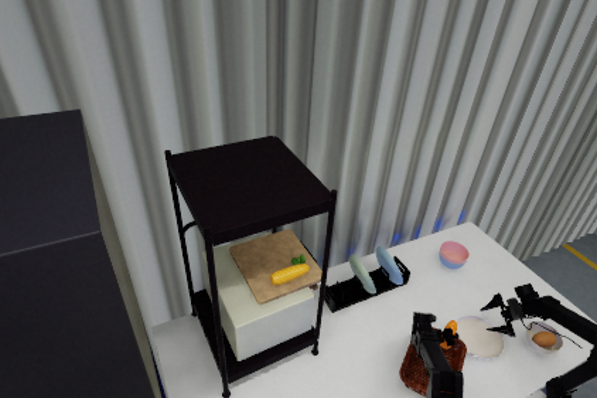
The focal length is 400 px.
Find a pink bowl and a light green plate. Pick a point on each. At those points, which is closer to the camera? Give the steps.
Pink bowl: pixel (449, 248), depth ≈ 206.3 cm
Light green plate: pixel (361, 271), depth ≈ 169.9 cm
Compare the depths: 169.9 < 206.3
Closer: light green plate
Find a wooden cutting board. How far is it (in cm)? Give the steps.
Location: (253, 254)
Edge pixels: (243, 277), (309, 251)
Span in the image = sqrt((309 - 243)^2 + (277 - 251)^2) = 71 px
Real span ≈ 26.7 cm
Distance from the camera = focal length * real span / span in the image = 400 * 26.7 / 71 = 150.4 cm
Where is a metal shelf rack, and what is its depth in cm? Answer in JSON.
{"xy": [272, 176], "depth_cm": 118.5}
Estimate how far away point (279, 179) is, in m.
1.176
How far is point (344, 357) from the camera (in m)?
1.569
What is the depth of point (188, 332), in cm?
160.6
